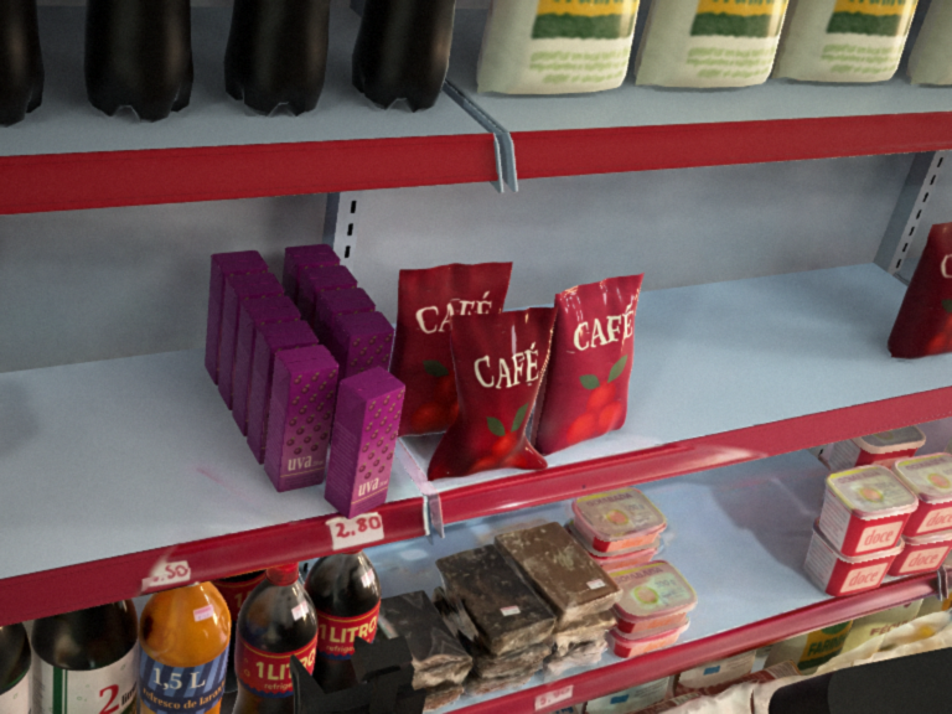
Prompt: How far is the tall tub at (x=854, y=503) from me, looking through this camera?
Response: Roughly 1.61 m.

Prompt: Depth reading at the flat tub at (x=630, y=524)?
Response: Roughly 1.57 m.

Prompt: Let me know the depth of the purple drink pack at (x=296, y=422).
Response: Roughly 1.12 m.

